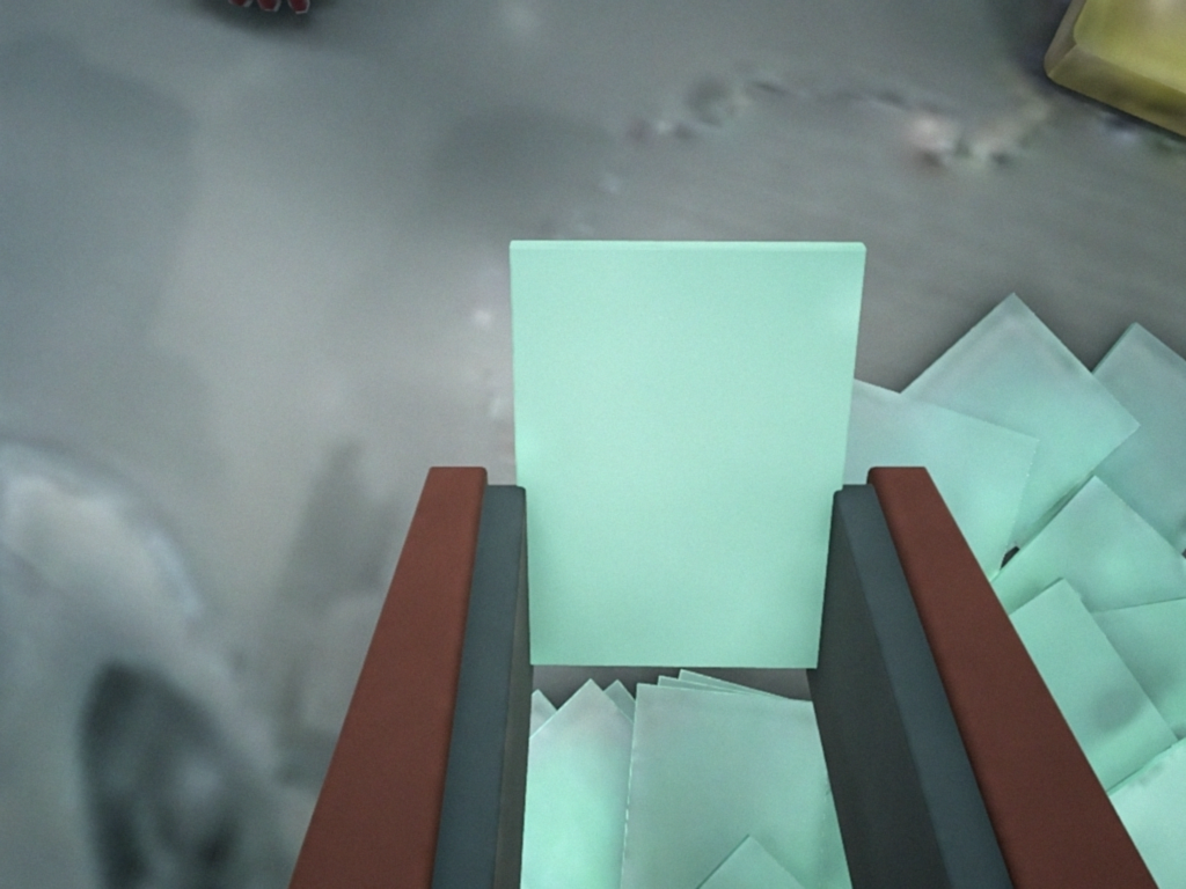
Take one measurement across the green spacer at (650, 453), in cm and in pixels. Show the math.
Physical span ≈ 2.4 cm
Edges: (515, 453), (845, 455)
Apparent span = √((845 − 515)² + (455 − 453)²) = 330 px
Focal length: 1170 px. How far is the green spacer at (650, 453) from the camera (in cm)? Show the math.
Depth = focal length × physical span ÷ apparent span = 1170 × 2.4 ÷ 330 = 8.5 cm
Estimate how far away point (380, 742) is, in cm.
6.4
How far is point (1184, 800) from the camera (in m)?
0.139
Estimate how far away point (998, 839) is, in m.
0.060
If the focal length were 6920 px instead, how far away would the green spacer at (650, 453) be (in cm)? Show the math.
Depth = focal length × physical span ÷ apparent span = 6920 × 2.4 ÷ 330 = 50.3 cm
